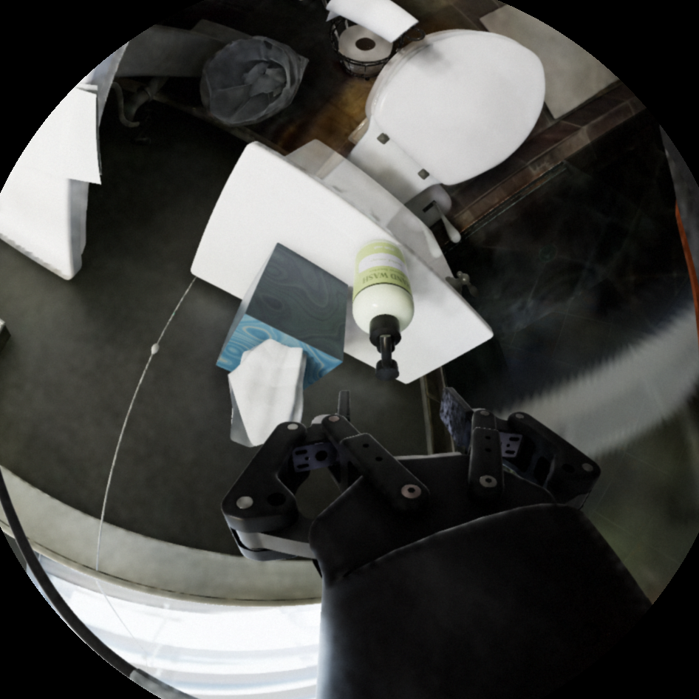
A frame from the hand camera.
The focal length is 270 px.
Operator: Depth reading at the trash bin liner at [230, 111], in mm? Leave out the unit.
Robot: 503
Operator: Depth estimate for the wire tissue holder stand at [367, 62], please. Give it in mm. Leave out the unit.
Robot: 332
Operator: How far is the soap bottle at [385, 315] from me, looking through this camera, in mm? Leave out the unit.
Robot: 239
